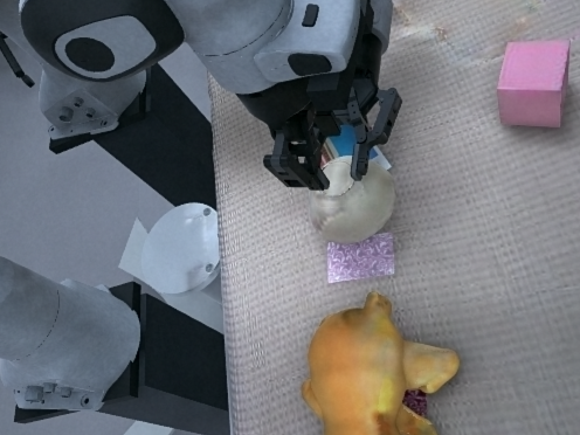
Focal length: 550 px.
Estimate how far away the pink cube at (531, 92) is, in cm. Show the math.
Physical span ≈ 10.0 cm
Edge pixels: (530, 126), (535, 40)
Apparent span = √((535 − 530)² + (126 − 40)²) = 86 px
Distance from the camera = focal length × physical span / apparent span = 550 × 10.0 / 86 = 64.0 cm
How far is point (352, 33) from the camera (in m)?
0.409
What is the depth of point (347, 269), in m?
0.710
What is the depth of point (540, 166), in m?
0.667
